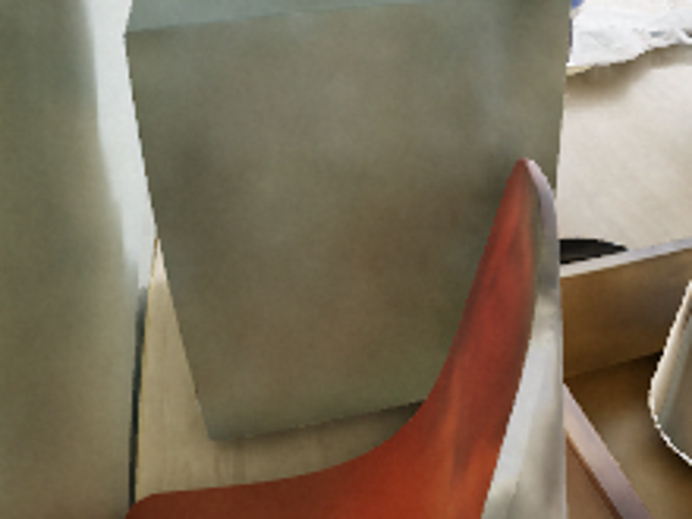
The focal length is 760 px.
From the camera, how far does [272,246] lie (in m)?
0.203

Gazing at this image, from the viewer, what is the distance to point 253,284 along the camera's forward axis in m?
0.209

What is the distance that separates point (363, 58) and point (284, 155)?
0.103ft

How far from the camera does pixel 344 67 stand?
0.588ft

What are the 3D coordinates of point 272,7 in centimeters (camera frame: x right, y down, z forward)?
(-1.9, -5.9, 17.4)

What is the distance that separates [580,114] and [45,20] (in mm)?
321

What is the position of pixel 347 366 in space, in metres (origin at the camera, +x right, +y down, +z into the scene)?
(0.000, 0.033, 0.232)

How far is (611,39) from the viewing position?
45.8 cm

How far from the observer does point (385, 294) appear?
22.0 centimetres

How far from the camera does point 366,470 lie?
21.8 centimetres

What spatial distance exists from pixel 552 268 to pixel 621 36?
39.8 cm

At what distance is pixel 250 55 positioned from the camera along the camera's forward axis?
173 mm

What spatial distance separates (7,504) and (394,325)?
12.8cm

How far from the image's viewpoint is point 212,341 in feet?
0.711

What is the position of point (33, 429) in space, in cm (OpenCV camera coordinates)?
(-6.9, 3.8, 15.4)

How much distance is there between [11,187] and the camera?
16.2 cm
